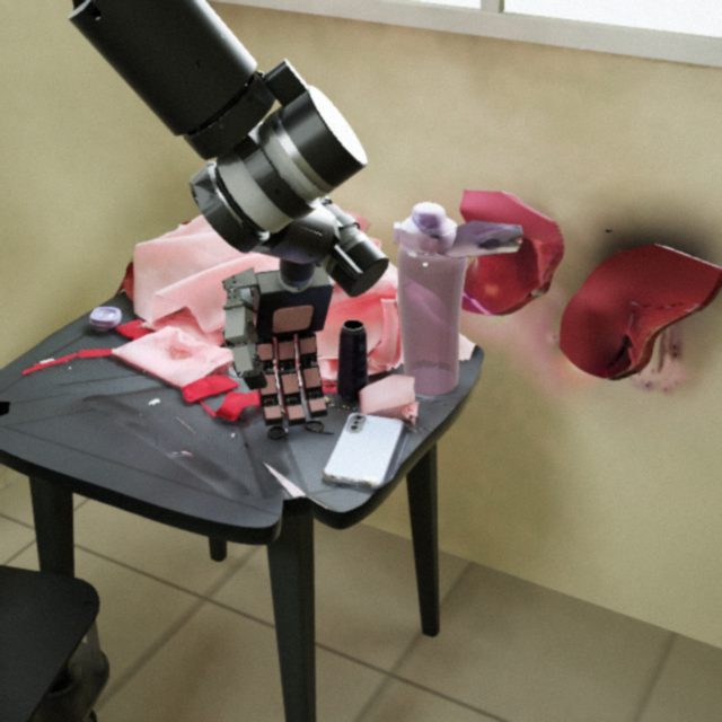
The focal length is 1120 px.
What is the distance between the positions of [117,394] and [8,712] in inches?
20.09

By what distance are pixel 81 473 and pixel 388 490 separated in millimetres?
447

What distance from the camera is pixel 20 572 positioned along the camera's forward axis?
1.853 m

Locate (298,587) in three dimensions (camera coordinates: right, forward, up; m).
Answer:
(-0.093, 1.660, -0.337)

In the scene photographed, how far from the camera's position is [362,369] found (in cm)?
176.4

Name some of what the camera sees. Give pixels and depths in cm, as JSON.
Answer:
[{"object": "smartphone", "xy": [378, 442], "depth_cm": 166.9}, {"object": "folded red fabric offcut", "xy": [240, 401], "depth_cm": 174.7}, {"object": "pink stitched fabric", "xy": [194, 358], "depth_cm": 186.8}, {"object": "black thread spool", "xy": [354, 362], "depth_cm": 175.1}, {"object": "purple water bottle", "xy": [432, 355], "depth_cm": 177.0}]

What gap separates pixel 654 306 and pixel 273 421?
633 mm

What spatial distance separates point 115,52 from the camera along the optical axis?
1.012 meters

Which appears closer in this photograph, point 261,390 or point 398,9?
point 261,390

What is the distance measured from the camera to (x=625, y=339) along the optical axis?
1.798 meters

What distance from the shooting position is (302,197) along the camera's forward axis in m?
1.100

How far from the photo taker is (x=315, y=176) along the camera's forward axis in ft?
3.554

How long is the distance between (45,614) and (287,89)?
104.8 centimetres

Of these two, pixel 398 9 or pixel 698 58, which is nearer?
pixel 698 58

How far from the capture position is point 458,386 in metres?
1.835

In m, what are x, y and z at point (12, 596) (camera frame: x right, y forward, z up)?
(-0.562, 1.802, -0.380)

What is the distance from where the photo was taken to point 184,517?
1546mm

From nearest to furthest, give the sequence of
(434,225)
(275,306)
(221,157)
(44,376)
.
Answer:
(221,157) → (275,306) → (434,225) → (44,376)
